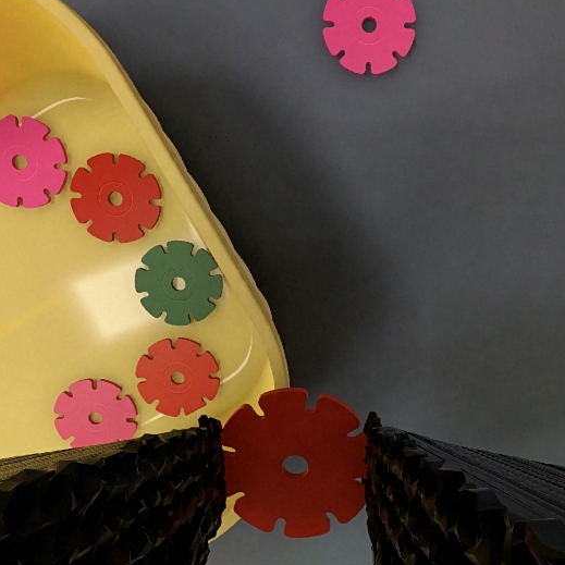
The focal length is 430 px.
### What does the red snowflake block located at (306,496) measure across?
about 0.029 metres

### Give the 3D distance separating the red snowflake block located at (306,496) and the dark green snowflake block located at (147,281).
about 0.110 metres

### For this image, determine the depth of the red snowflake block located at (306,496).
about 0.089 metres

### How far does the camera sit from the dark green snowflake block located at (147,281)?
about 0.167 metres

